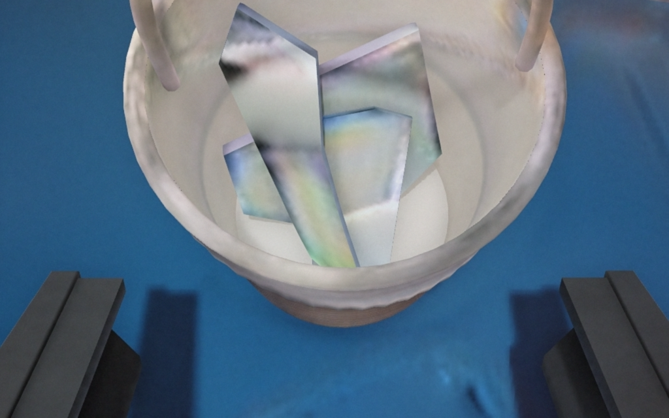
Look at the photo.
If we only count the gripper's forward direction, how far is the point at (423, 81) from the fingertips? (in centimeters)
About 3.4 cm.

if the hand moves 5 cm straight ahead, does it still fall short of the point at (297, 252)
Yes or no?
No.

I'm aiming for the point at (297, 252): left or right from here?
Left.

Along the gripper's forward direction, how far do the fingertips have left to the point at (353, 144)? (in centimeters)
About 3.0 cm.

Is the point at (423, 81) left or right of the robot hand?
Right.

